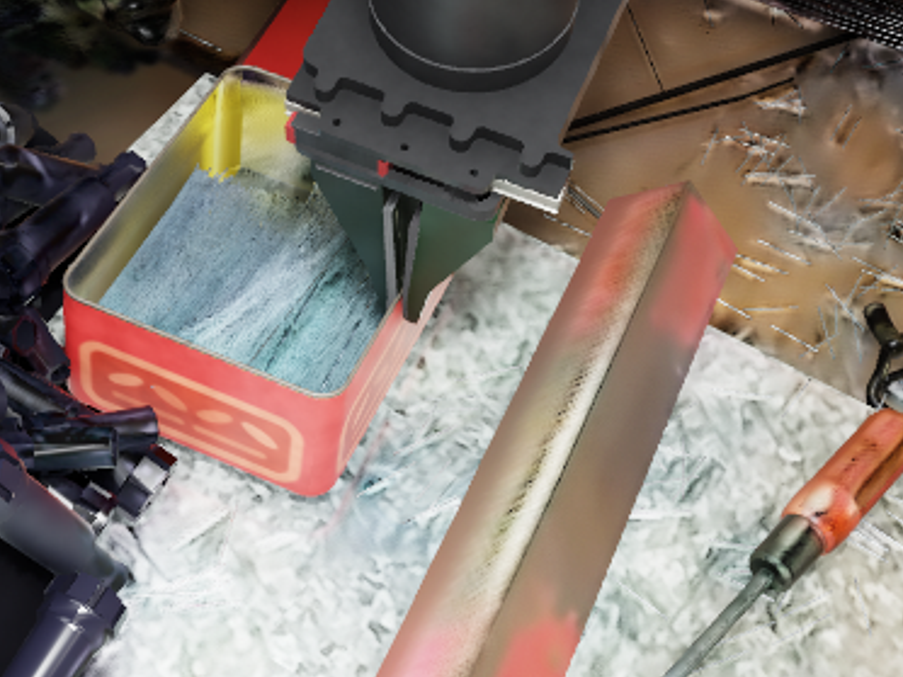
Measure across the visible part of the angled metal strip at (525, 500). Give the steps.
Real size ≈ 5.0 cm
Opposite edges: (474, 475), (617, 545)
Apparent size = sqrt((617 - 474)^2 + (545 - 475)^2) = 159 px
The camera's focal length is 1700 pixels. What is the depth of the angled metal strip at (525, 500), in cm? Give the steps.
Distance from the camera = focal length * real size / apparent size = 1700 * 5.0 / 159 = 53.5 cm
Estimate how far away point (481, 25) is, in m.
0.43
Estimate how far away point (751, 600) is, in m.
0.52
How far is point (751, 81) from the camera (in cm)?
73.0
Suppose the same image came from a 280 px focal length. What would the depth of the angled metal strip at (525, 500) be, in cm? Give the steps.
Distance from the camera = focal length * real size / apparent size = 280 * 5.0 / 159 = 8.8 cm
